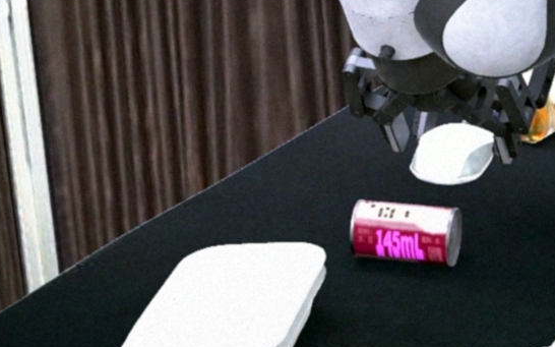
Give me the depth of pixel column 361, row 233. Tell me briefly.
Close to 1.44 meters.
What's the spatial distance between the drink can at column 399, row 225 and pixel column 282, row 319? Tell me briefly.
Looks like 0.21 meters.
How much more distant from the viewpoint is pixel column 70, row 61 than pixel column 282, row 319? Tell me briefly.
Just about 0.90 meters.
